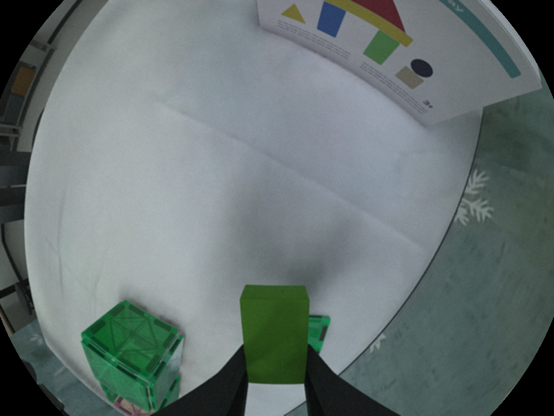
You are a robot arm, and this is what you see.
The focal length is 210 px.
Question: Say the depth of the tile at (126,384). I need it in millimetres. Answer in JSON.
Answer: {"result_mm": 97}

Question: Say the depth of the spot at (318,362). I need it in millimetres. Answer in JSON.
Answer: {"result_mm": 71}

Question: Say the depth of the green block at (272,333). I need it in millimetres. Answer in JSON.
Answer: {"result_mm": 79}

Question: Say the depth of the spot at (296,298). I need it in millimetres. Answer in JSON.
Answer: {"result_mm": 79}

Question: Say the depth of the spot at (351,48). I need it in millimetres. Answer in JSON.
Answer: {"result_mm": 118}

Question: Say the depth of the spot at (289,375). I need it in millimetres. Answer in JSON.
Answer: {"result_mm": 81}

